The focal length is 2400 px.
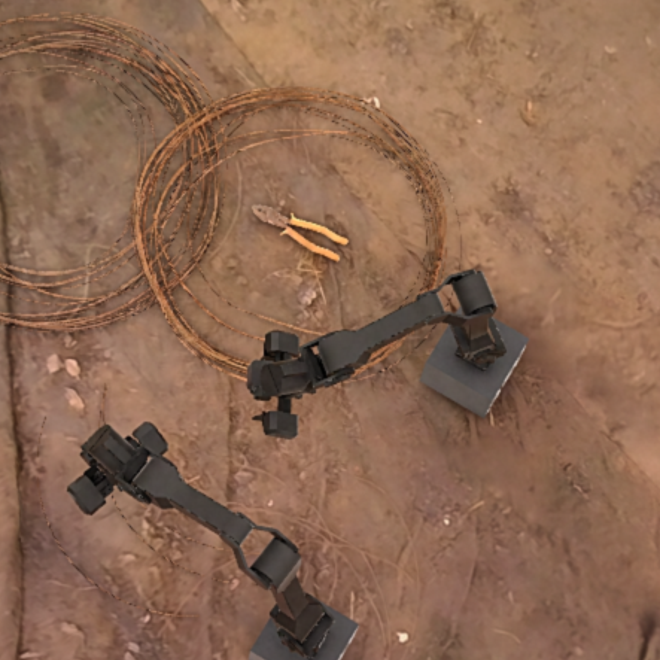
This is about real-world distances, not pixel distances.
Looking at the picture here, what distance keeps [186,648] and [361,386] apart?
23.27 inches

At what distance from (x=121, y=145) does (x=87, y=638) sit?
95.7cm

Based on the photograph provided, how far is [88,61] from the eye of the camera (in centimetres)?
463.0

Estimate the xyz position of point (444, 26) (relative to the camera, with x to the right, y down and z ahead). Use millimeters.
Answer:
(225, -597, 4718)

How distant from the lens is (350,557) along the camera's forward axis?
4.392 m

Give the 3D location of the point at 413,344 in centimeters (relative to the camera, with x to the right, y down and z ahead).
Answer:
(15.7, 2.8, 453.7)

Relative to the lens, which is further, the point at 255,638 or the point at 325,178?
the point at 325,178

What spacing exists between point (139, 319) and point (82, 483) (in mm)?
505

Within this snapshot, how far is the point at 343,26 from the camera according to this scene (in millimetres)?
4717

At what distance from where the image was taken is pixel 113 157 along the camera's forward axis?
180.34 inches

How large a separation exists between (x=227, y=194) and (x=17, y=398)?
56.7cm

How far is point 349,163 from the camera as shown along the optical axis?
4635 millimetres

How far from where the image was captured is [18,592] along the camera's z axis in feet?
14.064

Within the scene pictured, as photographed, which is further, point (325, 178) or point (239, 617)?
point (325, 178)

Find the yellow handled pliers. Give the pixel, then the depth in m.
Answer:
(268,215), 4.562 m

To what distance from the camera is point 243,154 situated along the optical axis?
461.4 centimetres

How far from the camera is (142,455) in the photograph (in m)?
3.978
